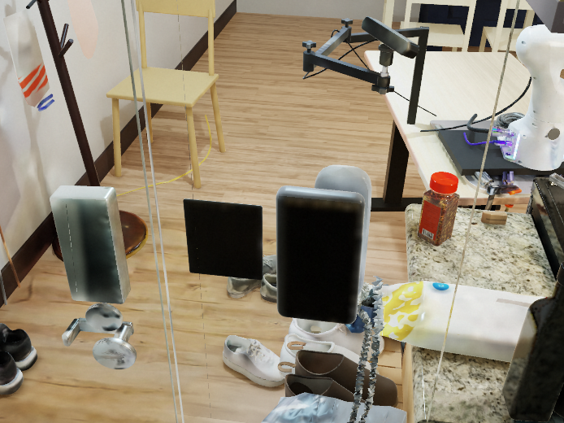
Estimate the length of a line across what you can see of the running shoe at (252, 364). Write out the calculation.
Physical size ~ 11.8 cm
Edge pixels: (245, 376), (264, 345)
Size in the image = sqrt((264 - 245)**2 + (376 - 345)**2) = 36 px
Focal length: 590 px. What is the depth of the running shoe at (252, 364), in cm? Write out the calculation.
Depth = focal length * physical size / size in the image = 590 * 11.8 / 36 = 193.4 cm
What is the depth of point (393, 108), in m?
2.102
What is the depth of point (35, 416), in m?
1.860
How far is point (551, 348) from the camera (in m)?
0.797
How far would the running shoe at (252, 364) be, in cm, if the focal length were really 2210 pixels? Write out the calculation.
Depth = focal length * physical size / size in the image = 2210 * 11.8 / 36 = 724.4 cm
